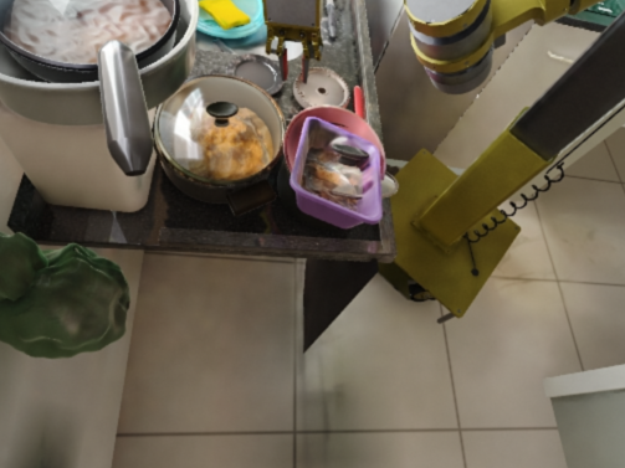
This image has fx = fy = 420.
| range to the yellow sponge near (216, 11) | 38 inches. |
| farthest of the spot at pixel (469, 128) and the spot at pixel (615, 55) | The spot at pixel (469, 128). |
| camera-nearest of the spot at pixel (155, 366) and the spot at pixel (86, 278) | The spot at pixel (86, 278). |
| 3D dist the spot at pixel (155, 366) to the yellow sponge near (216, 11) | 43 inches. |
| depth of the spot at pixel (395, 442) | 57 inches. |
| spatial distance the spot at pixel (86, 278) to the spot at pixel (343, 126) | 18 inches. |
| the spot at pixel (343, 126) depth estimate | 28 inches. |
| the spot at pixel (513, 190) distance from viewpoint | 45 inches. |
